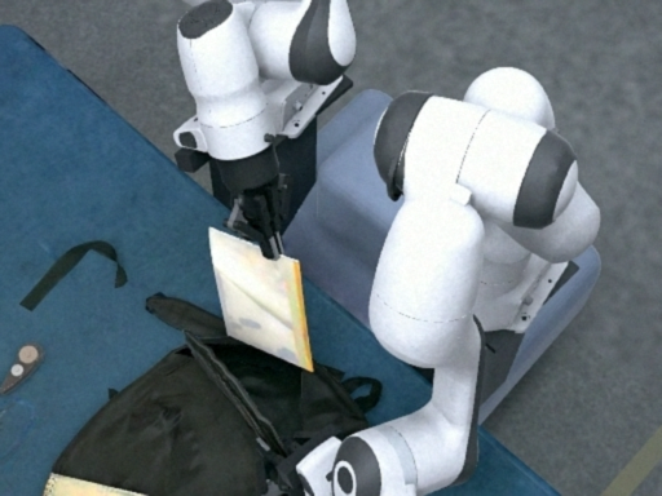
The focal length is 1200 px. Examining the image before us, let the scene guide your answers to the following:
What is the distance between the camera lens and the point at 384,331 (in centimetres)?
126.4

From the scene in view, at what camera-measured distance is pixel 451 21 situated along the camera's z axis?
3102mm

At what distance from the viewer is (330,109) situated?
2972 mm

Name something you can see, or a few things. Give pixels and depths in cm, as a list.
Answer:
- folder [265,317]: 169.2 cm
- correction tape dispenser [35,351]: 181.5 cm

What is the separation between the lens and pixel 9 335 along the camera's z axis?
1.843m

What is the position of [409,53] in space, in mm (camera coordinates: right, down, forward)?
(199, -494, 3053)

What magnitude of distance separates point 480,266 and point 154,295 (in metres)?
0.772

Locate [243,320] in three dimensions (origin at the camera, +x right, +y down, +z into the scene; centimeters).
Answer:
(-12.6, 10.5, 173.2)

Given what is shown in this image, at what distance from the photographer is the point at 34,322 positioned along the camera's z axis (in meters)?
1.854

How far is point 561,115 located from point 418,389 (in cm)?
135.2

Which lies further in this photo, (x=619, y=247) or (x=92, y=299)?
(x=619, y=247)

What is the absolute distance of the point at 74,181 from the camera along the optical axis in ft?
6.464

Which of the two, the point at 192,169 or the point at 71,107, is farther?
the point at 71,107

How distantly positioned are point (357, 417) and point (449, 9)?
5.318ft

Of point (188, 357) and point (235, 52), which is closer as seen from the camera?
point (235, 52)

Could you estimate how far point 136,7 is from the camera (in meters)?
3.108

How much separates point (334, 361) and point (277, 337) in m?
0.156

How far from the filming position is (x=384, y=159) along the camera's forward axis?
1.260 metres
